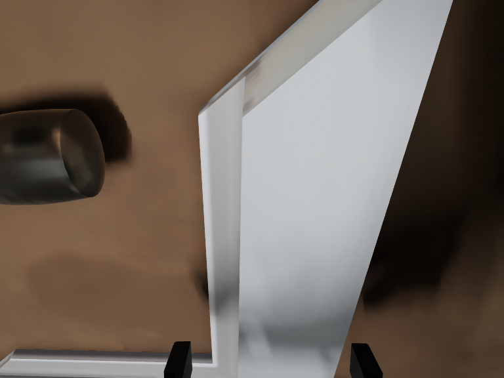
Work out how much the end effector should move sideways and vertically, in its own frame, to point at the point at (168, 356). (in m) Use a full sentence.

The alignment correction needed for the point at (168, 356) in the gripper frame is 0.058 meters to the left and 0.035 meters down.

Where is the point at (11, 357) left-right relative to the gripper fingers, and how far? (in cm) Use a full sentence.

Lining my fingers up with the point at (11, 357) takes a sideways move of 14.8 centimeters to the left.

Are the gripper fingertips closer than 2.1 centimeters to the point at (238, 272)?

no

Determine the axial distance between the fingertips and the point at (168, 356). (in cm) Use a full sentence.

Moving straight along its axis, the tool tip reaches the level of the point at (168, 356) after 4.6 centimeters.

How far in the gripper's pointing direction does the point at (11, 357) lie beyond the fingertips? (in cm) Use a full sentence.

Depth-wise, along the approach, the point at (11, 357) lies in front of the fingers by 4.4 centimeters.

